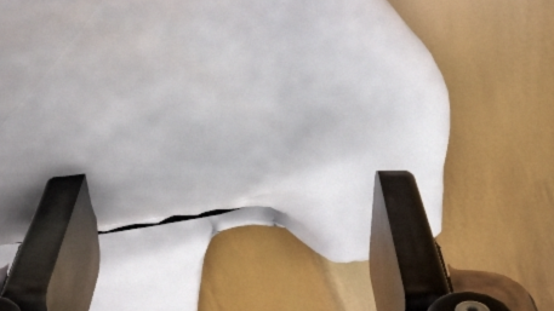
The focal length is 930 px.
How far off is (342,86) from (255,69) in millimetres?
17

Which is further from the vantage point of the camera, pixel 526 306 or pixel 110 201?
pixel 110 201

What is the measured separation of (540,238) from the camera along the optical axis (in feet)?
0.791

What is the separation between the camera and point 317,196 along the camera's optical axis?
0.203 metres

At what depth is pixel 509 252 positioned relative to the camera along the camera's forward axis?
243 mm

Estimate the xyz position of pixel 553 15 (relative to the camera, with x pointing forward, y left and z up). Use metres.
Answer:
(0.211, -0.062, 0.032)

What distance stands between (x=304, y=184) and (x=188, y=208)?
0.095 ft

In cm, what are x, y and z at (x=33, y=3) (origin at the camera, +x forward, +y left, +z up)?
(16.0, 4.2, 2.6)

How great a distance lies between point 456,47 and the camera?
21.4 centimetres

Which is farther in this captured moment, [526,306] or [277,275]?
[277,275]

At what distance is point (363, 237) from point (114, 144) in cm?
7.2

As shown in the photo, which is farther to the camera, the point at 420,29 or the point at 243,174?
the point at 420,29

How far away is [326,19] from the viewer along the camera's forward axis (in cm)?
17.0

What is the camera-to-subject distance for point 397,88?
176 mm

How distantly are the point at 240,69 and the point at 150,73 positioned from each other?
0.057 feet

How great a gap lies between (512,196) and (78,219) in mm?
123

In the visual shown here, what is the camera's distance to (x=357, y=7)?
0.561 feet

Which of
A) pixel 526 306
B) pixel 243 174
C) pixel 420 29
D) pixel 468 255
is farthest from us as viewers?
pixel 468 255

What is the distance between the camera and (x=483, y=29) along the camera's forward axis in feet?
0.697

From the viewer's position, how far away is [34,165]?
155 mm

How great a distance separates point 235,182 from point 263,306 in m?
0.080

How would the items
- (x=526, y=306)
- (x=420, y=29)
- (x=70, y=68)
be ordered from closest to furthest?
(x=526, y=306) → (x=70, y=68) → (x=420, y=29)

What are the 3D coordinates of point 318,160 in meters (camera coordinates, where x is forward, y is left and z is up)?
(0.189, -0.008, -0.001)
